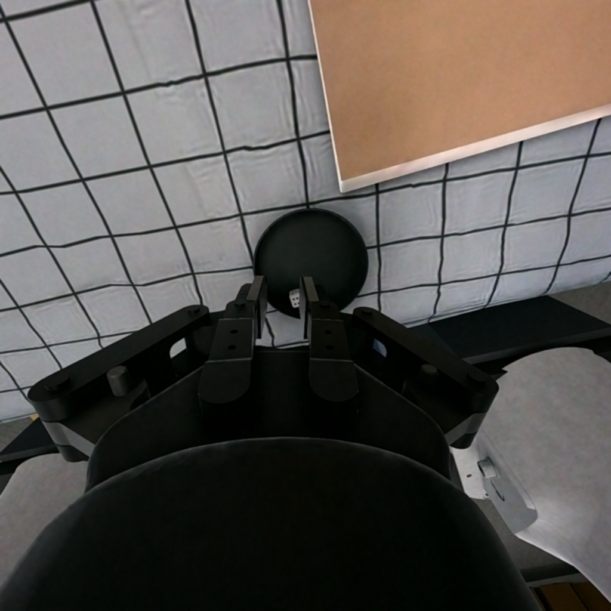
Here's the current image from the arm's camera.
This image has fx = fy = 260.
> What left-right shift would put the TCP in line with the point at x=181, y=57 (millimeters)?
52 mm left.
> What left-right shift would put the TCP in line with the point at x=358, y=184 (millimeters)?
50 mm right.
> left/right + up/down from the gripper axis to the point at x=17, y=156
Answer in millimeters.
162 mm left / 75 mm up.
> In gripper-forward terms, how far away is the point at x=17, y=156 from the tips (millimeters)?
54 mm.
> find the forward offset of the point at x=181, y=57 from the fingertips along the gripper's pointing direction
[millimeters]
51 mm.
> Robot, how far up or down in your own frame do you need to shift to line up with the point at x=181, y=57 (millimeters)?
123 mm up.
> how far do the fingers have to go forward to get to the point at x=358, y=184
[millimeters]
40 mm.
